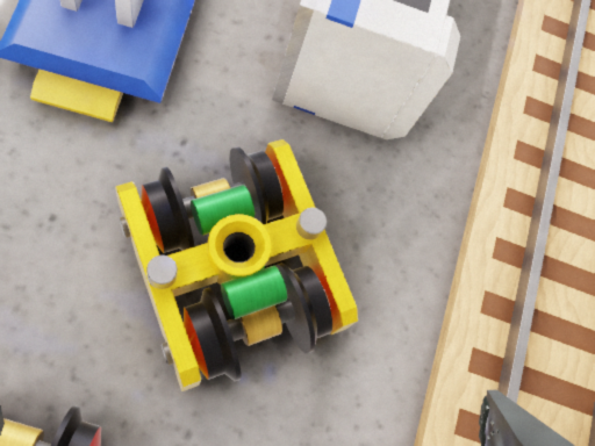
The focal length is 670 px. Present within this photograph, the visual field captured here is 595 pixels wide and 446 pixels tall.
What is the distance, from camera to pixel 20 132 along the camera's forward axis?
0.787 ft

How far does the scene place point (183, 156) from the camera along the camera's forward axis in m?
0.25

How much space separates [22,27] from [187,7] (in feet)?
0.20

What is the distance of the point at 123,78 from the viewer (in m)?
0.24

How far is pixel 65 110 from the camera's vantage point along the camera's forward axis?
0.25 m

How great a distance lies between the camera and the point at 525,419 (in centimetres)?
9.3

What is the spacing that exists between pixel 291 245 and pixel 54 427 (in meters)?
0.10

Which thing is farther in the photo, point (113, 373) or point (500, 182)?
point (500, 182)

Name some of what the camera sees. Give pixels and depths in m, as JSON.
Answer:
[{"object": "bogie", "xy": [215, 206], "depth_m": 0.210}]

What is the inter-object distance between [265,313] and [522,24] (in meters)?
0.17

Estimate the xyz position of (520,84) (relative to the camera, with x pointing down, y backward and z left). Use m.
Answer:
(-0.058, -0.277, -0.093)

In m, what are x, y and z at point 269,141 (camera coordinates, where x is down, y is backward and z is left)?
(-0.032, -0.257, 0.011)

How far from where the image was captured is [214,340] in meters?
0.20

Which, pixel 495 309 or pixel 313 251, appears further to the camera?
pixel 495 309

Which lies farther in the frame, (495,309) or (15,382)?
(495,309)

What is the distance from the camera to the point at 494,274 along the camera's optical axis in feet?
0.81

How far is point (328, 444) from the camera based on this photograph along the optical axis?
8.82 inches

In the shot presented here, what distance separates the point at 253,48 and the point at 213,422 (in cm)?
14.6
